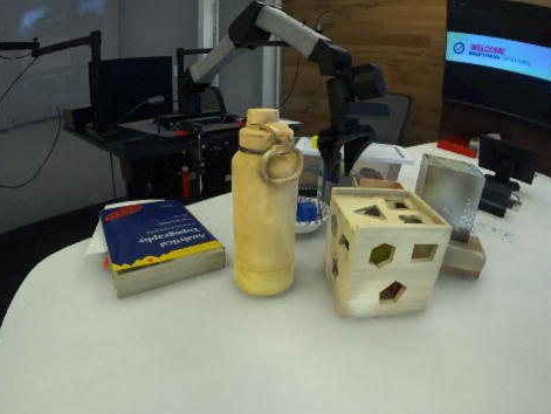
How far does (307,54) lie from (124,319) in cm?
60.1

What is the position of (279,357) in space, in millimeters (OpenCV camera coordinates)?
(5, 178, 349)

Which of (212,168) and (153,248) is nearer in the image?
(153,248)

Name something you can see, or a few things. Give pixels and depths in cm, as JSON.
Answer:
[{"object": "book", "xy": [159, 235], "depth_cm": 52.3}, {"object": "black tablet", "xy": [491, 157], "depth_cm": 109.9}, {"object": "wooden shape sorter box", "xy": [422, 246], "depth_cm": 43.3}, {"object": "yellow water bottle", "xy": [274, 270], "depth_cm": 43.7}]

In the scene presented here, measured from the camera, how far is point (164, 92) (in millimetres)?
1192

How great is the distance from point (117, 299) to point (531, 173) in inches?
55.62

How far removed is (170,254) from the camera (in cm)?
47.1

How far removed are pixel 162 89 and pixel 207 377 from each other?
3.801ft

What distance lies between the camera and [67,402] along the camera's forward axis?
0.250m

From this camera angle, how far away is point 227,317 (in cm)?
41.1

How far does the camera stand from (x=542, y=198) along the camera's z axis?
1.010 meters

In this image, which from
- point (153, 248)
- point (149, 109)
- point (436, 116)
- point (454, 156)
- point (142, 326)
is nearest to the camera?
point (142, 326)

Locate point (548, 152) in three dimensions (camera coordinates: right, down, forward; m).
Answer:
(1.637, -0.368, 1.413)

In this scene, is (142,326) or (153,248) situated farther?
(153,248)

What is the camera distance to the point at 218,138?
831mm

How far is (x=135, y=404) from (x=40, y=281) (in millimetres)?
333

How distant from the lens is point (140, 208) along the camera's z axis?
615 mm

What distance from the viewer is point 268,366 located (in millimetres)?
335
